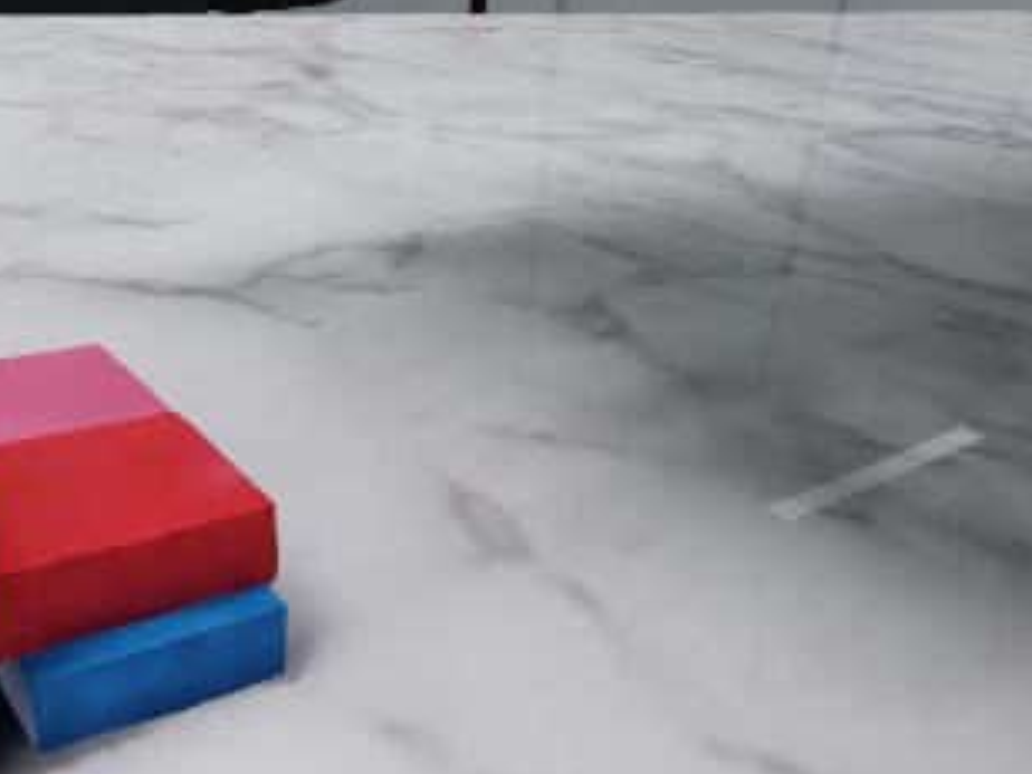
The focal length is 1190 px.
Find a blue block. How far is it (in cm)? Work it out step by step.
Pixel: (192, 671)
Edge pixels: (16, 710), (287, 627)
Span in the image = sqrt((287 - 16)**2 + (710 - 627)**2) = 283 px
Physical span ~ 2.0 cm
Distance = focal length * physical span / span in the image = 1190 * 2.0 / 283 = 8.4 cm
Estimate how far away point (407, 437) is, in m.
0.136
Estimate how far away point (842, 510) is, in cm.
12.7
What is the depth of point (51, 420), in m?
0.103
